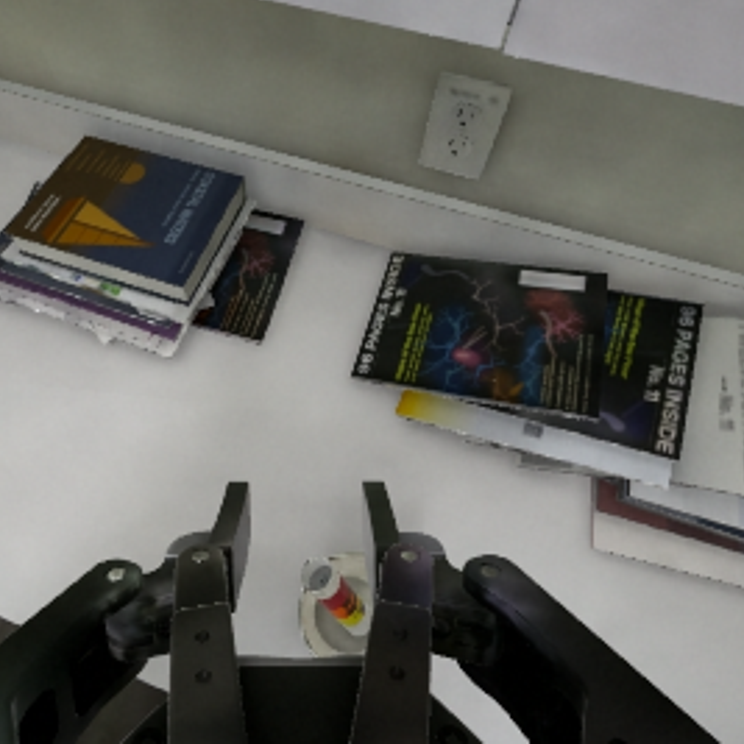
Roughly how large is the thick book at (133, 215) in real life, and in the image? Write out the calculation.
Real size ≈ 24.5 cm
Edges: (42, 187), (222, 243)
Size in pixels = √((222 - 42)² + (243 - 187)²) = 189 px
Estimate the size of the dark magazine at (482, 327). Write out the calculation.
Real size ≈ 27.0 cm
Edges: (373, 309), (604, 348)
Size in pixels = √((604 - 373)² + (348 - 309)²) = 234 px
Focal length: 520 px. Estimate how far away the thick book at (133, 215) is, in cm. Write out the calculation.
Depth = focal length × real size / size in pixels = 520 × 24.5 / 189 = 67.4 cm
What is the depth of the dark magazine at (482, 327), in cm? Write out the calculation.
Depth = focal length × real size / size in pixels = 520 × 27.0 / 234 = 60.0 cm
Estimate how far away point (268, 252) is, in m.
0.719
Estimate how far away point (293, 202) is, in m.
0.723
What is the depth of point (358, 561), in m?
0.470
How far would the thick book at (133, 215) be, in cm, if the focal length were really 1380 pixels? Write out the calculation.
Depth = focal length × real size / size in pixels = 1380 × 24.5 / 189 = 178.9 cm
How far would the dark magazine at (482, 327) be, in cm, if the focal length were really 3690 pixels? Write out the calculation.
Depth = focal length × real size / size in pixels = 3690 × 27.0 / 234 = 425.8 cm
